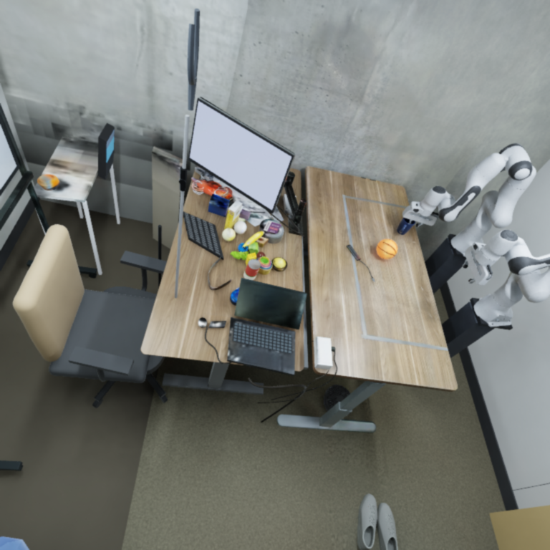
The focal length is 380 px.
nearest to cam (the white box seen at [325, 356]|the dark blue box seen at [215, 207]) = The white box.
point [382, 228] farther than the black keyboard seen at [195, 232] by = 0.34m.
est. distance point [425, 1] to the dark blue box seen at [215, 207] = 1.46m.
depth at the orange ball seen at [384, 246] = 2.17m.
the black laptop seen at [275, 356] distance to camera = 1.76m.
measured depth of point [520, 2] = 1.84m.
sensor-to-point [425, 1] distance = 1.85m.
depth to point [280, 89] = 2.21m.
